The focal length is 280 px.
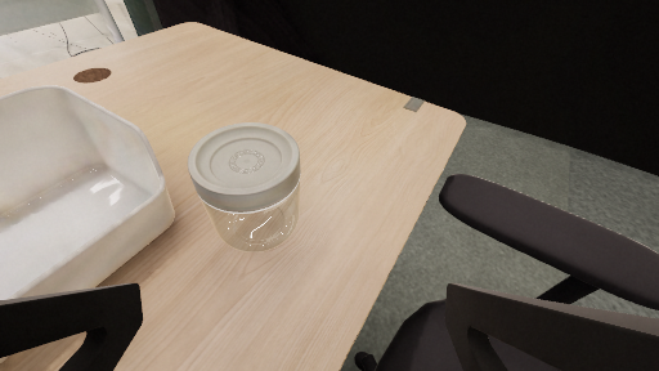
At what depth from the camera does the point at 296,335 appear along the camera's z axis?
205 mm

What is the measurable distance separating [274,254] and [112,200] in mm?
169

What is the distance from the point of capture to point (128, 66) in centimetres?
45.8

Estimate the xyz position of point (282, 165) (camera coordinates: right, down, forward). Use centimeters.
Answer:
(-3.4, -1.5, 20.7)

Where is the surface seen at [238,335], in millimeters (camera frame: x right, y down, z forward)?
(-65, 107, 203)

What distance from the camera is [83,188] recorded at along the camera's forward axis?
0.915ft

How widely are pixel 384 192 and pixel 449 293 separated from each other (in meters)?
0.219

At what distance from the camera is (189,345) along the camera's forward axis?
196 millimetres

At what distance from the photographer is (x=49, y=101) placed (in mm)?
248

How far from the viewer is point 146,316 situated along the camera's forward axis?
20.8 cm

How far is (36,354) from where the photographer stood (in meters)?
0.187

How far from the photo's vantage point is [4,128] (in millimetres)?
233

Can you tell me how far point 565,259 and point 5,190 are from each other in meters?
0.545

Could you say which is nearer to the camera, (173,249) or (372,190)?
(173,249)

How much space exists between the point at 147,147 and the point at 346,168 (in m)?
0.194

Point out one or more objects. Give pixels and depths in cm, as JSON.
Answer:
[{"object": "clear glass jar", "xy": [273, 218], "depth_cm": 20.9}, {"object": "grey lid", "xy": [241, 156], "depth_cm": 21.4}]

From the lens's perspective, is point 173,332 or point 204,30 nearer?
point 173,332
